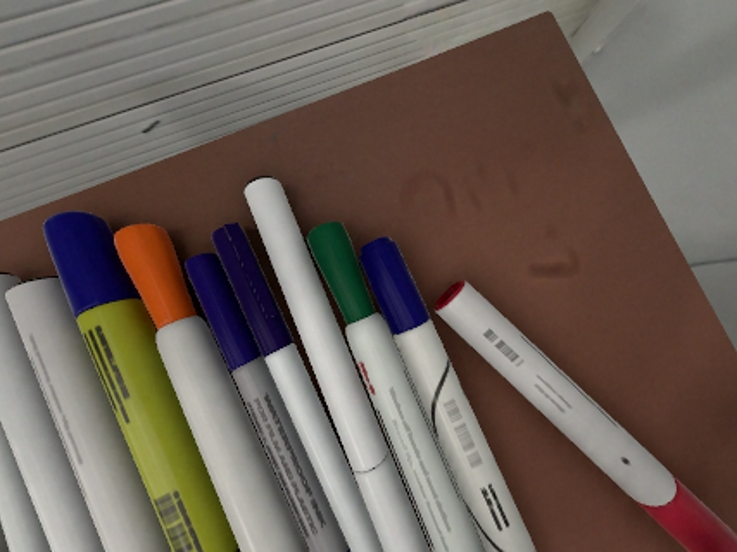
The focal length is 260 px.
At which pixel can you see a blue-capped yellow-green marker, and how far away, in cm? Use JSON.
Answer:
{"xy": [168, 432], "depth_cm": 8.2}

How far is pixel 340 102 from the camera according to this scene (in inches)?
4.54

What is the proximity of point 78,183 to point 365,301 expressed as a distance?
470mm

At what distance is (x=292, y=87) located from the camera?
334mm

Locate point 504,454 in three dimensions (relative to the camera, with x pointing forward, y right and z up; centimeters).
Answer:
(10.2, 5.5, -7.1)

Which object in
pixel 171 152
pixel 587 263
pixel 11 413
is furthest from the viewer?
pixel 171 152

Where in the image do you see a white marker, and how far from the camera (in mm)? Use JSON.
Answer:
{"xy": [347, 409], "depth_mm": 87}

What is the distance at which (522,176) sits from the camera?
116mm

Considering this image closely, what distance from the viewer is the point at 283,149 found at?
0.111 metres

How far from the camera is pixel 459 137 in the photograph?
0.117 metres

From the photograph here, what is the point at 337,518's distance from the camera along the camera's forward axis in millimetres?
88

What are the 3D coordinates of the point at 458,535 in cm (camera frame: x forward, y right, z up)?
(8.2, 2.9, -8.3)

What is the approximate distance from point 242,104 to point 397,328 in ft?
1.236

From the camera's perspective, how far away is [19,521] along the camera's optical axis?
0.081 m

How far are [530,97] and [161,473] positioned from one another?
206mm

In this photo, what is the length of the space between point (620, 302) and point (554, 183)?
0.060 m

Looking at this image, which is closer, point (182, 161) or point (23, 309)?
point (23, 309)

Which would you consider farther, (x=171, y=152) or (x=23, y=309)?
(x=171, y=152)

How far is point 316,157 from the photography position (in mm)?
112
